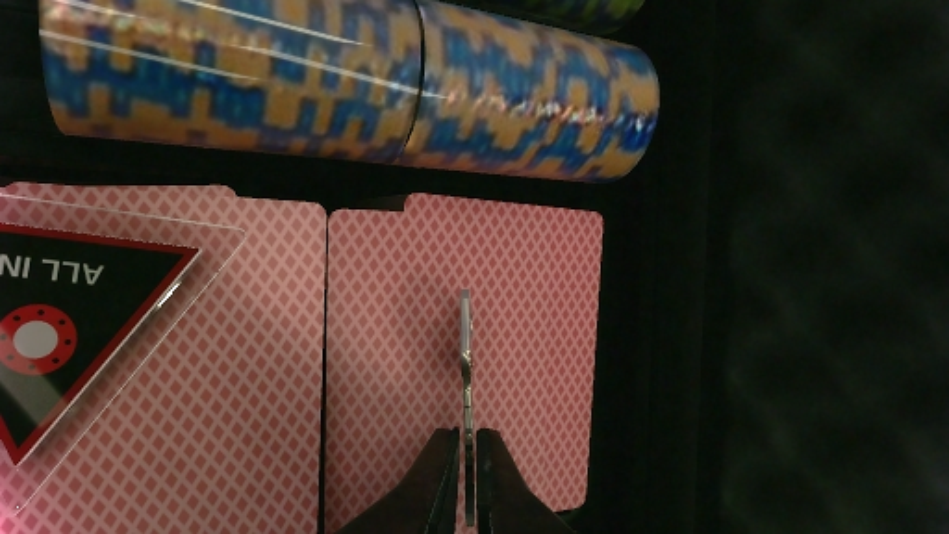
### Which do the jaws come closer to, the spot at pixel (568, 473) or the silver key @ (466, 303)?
The silver key @ (466, 303).

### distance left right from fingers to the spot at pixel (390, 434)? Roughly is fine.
Left by 2 cm.

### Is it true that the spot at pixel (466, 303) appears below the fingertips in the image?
No.

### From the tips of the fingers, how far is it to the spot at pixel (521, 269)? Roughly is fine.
5 cm.

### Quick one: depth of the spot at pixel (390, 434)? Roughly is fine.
15 cm.

